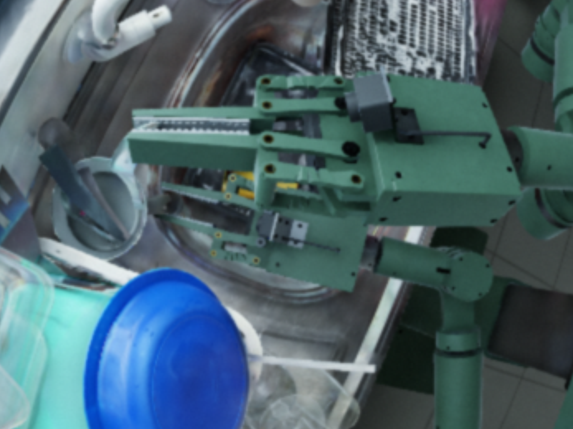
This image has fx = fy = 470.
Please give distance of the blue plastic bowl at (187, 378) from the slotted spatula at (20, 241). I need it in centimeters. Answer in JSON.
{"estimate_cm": 20.5}
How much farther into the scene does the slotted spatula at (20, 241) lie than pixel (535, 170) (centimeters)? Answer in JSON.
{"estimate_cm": 11.3}
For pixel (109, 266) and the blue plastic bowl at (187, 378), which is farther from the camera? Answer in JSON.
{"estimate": "pixel (109, 266)"}
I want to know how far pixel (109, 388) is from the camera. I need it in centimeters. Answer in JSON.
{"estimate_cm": 31.1}
